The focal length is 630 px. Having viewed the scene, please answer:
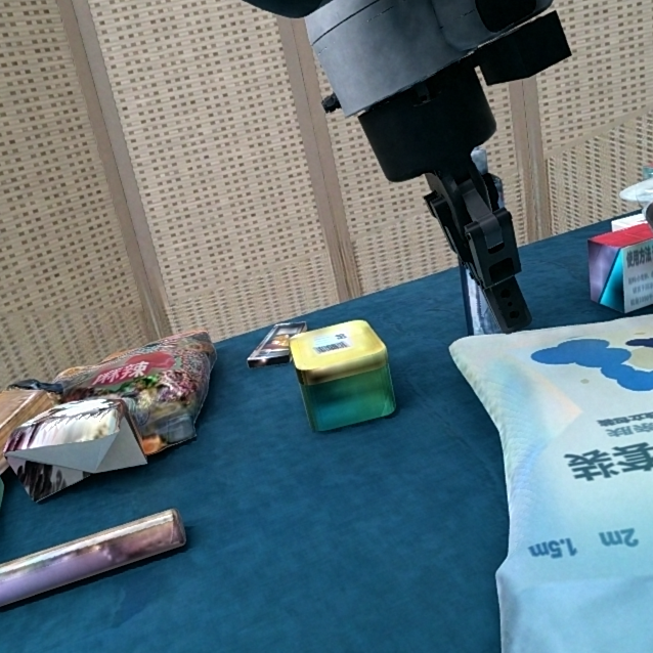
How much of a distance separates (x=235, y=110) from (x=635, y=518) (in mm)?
1302

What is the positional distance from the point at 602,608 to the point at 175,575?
240 mm

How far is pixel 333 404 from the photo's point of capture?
1.611ft

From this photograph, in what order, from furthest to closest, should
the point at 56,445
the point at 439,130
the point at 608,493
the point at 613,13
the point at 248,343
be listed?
the point at 613,13, the point at 248,343, the point at 56,445, the point at 439,130, the point at 608,493

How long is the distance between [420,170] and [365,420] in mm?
211

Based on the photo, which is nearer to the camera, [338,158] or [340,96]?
[340,96]

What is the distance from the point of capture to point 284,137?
1458 millimetres

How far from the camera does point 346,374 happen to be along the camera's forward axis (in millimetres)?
483

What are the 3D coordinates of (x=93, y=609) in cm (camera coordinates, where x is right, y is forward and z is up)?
(-13.7, 37.2, -16.6)

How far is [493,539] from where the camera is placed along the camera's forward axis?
358 mm

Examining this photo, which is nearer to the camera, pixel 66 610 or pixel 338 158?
pixel 66 610

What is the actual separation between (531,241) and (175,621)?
143.8cm

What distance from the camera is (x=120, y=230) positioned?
142.2 cm

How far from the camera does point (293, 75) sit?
4.648 ft

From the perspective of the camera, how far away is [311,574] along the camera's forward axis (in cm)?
36.2

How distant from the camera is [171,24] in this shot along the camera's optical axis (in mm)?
1336

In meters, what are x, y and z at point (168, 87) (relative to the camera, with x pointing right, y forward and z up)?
(-0.343, 1.373, 0.519)
